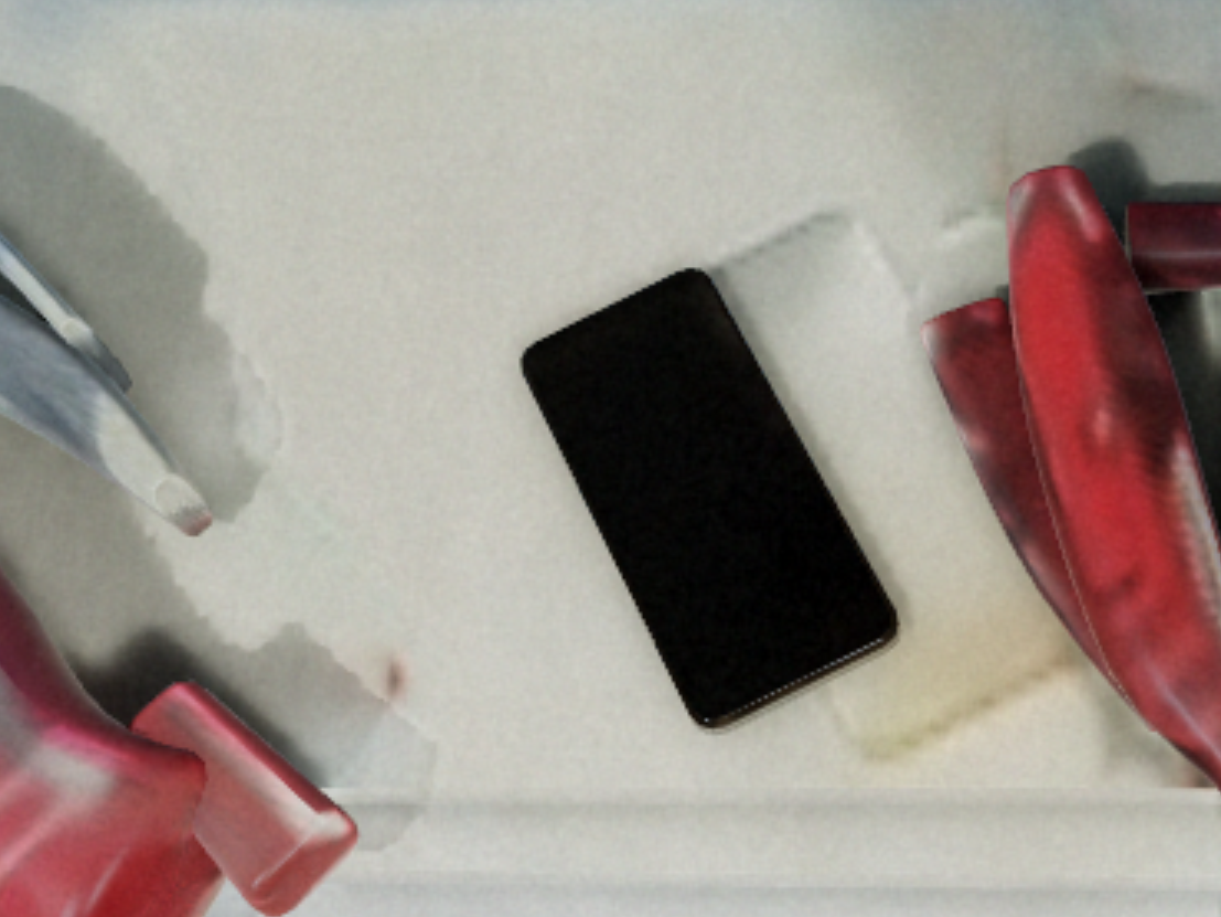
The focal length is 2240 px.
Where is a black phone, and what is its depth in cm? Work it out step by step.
Location: (723, 441)
Edge pixels: (607, 549), (807, 449)
Apparent span = sqrt((807 - 607)**2 + (549 - 449)**2) = 224 px
Actual span ~ 6.8 cm
Depth = focal length * actual span / apparent span = 2240 * 6.8 / 224 = 68.0 cm
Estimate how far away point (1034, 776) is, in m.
0.635
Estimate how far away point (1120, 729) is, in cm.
63.6
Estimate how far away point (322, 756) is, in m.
0.678
